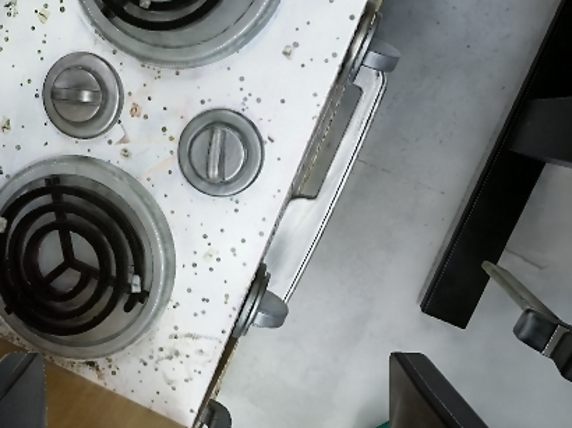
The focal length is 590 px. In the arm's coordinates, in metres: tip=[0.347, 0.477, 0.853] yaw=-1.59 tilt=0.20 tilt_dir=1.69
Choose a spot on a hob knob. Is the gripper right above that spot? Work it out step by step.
Hob knob: pixel (221, 148)
Where the gripper would land: (328, 149)
Error right in the picture ~ -0.047 m
Error up in the picture ~ 0.035 m
Picture right, in the arm's axes = (cos(yaw), sin(yaw)) = (cos(-1.59), sin(-1.59)) = (-0.019, -1.000)
Picture up, in the arm's axes = (-sin(yaw), cos(yaw)) = (1.000, -0.019)
Move = error right * picture right + error up * picture up = -0.047 * (-0.019, -1.000) + 0.035 * (1.000, -0.019) = (0.036, 0.046) m
Target = tip + move = (0.347, 0.477) + (0.036, 0.046) = (0.383, 0.523) m
Length of the move = sqrt(0.036**2 + 0.046**2) = 0.058 m
Lined up (within 0.02 m)? 0.058 >= 0.02, so no
